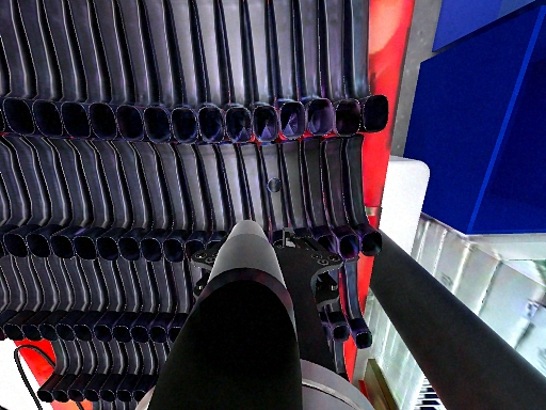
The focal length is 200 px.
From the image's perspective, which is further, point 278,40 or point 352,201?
point 352,201

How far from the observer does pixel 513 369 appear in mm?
252

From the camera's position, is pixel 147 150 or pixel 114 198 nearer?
pixel 147 150

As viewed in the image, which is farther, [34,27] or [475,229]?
[475,229]

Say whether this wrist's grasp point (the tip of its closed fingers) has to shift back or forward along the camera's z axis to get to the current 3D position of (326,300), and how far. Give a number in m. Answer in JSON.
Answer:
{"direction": "back", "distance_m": 0.077}

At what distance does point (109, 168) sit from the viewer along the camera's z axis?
239 mm

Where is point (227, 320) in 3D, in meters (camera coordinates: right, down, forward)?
(-0.004, 0.011, 0.020)

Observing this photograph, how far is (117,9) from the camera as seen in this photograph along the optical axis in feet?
0.63

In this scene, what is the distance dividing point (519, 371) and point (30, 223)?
2.075 ft

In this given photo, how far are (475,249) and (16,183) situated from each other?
1029 mm

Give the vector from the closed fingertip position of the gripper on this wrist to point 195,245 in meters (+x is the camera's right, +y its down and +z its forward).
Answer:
(-0.097, 0.024, 0.072)

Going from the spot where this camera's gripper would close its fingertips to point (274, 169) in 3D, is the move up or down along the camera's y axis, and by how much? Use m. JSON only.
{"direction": "up", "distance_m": 0.071}

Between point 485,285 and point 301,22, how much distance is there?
84.0 cm

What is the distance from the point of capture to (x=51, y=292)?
0.30 m

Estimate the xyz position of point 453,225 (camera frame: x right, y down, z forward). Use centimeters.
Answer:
(63.9, 7.4, 71.6)

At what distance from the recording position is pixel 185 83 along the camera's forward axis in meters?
0.21

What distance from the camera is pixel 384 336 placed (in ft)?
3.83

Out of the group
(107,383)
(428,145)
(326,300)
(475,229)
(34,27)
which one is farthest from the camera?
(428,145)

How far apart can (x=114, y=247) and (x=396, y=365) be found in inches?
55.18

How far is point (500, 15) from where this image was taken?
58.6cm

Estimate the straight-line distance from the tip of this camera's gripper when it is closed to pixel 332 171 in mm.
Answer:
111

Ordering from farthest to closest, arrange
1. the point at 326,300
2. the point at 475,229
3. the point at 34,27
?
the point at 475,229, the point at 34,27, the point at 326,300

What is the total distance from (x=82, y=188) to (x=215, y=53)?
225 mm

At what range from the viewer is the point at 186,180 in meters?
0.24

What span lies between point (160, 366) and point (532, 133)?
59.16 inches

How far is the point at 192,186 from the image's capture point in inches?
9.70

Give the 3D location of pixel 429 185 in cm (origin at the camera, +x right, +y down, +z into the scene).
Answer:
(63.6, -8.0, 82.4)
